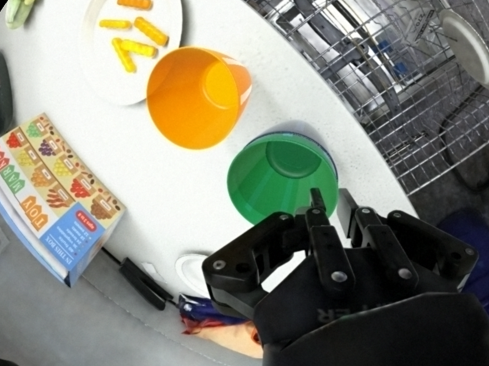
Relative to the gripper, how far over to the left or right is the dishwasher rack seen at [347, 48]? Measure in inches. right by 3.6 inches
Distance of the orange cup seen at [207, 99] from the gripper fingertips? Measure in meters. 0.151 meters
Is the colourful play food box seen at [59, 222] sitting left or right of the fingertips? left
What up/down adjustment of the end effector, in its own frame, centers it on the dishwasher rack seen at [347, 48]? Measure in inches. up by 7.5 inches
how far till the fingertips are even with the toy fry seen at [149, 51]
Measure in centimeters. 6.4 centimeters
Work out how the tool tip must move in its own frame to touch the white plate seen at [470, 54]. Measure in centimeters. right by 30.0 centimeters, up by 20.3 centimeters and forward by 18.6 centimeters
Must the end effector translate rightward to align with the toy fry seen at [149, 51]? no
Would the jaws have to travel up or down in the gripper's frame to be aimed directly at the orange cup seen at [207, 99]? up
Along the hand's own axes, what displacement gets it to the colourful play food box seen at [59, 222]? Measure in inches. left by 14.7 inches, down by 2.4 inches and forward by 1.1 inches
